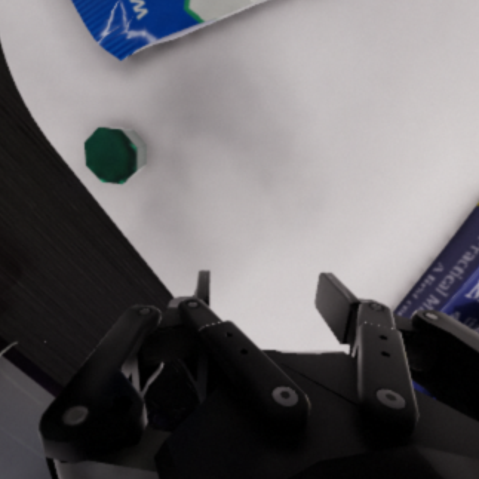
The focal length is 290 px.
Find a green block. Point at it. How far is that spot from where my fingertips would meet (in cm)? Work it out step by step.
Where the fingertips would meet: at (263, 283), depth ≈ 16.9 cm
Green block: at (111, 150), depth ≈ 20.7 cm
Ahead = object depth - fingertip depth = 20.7 - 16.9 = 3.8 cm
Right of the fingertips ≈ -9.9 cm
Down from the fingertips ≈ -9.1 cm
Straight-line distance = sqrt(ahead^2 + right^2 + down^2) = sqrt(3.8^2 + (-9.9)^2 + (-9.1)^2) = 14.0 cm
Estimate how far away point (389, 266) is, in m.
0.29
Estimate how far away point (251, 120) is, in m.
0.23
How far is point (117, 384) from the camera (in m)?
0.08
